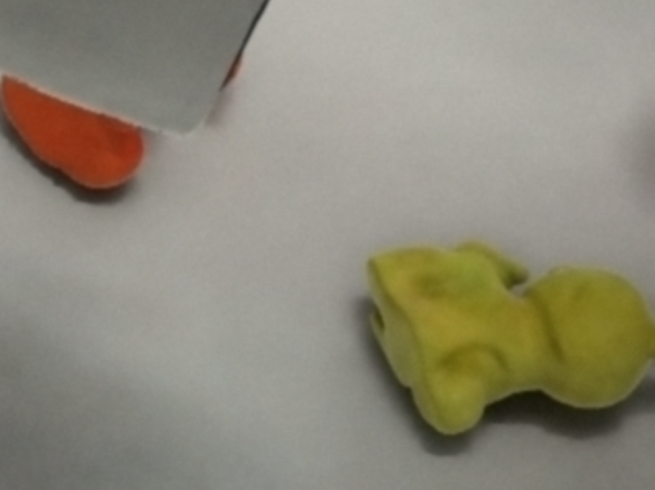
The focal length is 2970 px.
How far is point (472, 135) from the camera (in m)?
1.041
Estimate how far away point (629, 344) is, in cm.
94.5
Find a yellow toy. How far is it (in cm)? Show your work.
Location: (455, 331)
Edge pixels: (382, 348), (646, 304)
Size in the image = √((646 - 382)² + (348 - 304)²) = 268 px
True size ≈ 8.6 cm
Distance = focal length × true size / size in the image = 2970 × 8.6 / 268 = 95.3 cm
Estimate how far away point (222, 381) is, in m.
0.973
